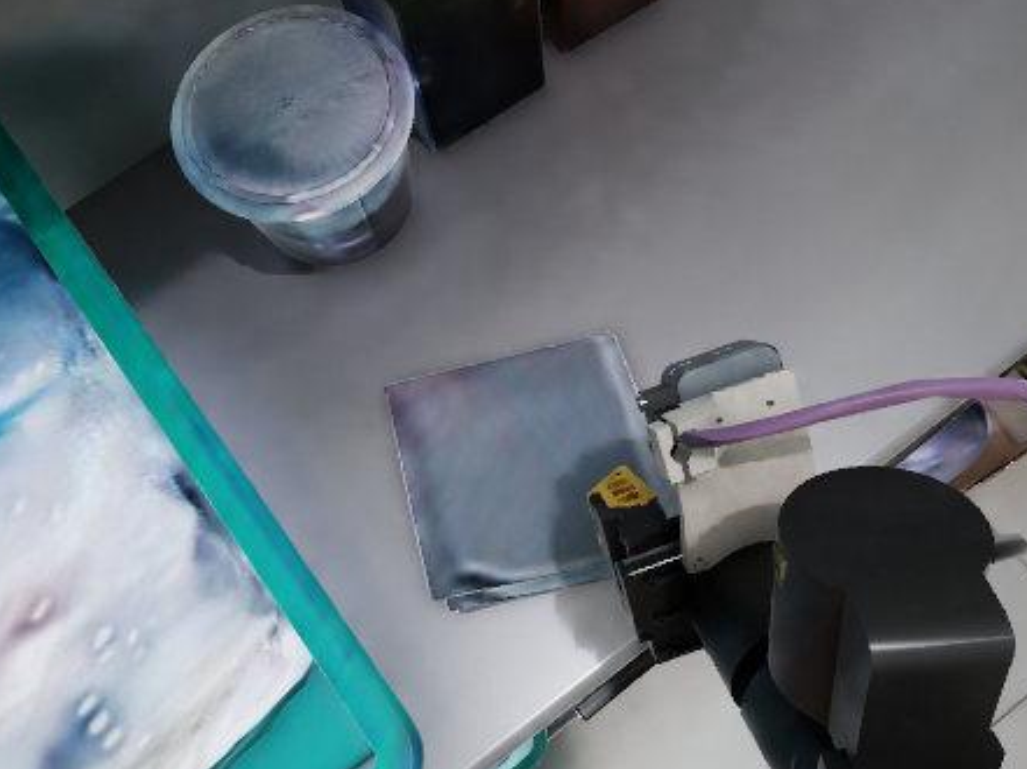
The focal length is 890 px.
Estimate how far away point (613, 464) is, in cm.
53.0
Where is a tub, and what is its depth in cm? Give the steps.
Location: (257, 129)
Endpoints: (172, 131), (407, 137)
Span in the image = sqrt((407 - 172)^2 + (137 - 131)^2) = 235 px
Real span: about 13.6 cm
Distance from the camera = focal length * real span / span in the image = 890 * 13.6 / 235 = 51.5 cm
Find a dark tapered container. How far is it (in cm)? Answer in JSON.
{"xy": [487, 61], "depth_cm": 54.8}
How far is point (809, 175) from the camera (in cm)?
57.6
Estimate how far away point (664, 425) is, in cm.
30.3
